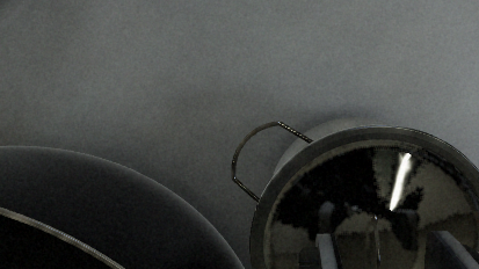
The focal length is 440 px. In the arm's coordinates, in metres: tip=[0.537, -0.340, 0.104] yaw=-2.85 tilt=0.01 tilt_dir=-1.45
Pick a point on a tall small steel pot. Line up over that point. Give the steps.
Tall small steel pot: pixel (364, 131)
Where the gripper would land: (373, 244)
Gap right in the picture ≈ -0.006 m
Gap up in the picture ≈ 0.045 m
Picture right, in the arm's axes = (cos(yaw), sin(yaw)) = (cos(-2.85), sin(-2.85)) = (-0.958, -0.287)
Picture up, in the arm's axes = (-sin(yaw), cos(yaw)) = (0.287, -0.958)
Move = gap right × picture right + gap up × picture up = -0.006 × (-0.958, -0.287) + 0.045 × (0.287, -0.958) = (0.019, -0.041) m
Goal = tip + move = (0.537, -0.340) + (0.019, -0.041) = (0.556, -0.381) m
Length of the move = √(0.019² + (-0.041)²) = 0.045 m
Lined up to begin with (within 0.02 m)? 0.045 ≥ 0.02, so no
